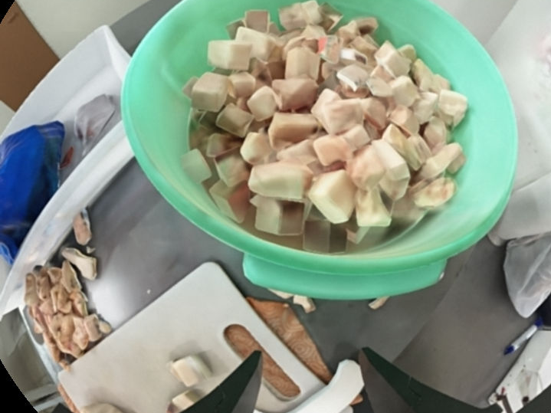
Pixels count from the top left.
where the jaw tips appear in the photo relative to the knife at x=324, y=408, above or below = above
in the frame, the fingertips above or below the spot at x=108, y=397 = above
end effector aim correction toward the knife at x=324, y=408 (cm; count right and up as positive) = [2.0, -13.1]
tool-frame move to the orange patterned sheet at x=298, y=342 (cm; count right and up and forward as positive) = [-0.5, -7.5, 7.8]
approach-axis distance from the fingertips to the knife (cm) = 2.9
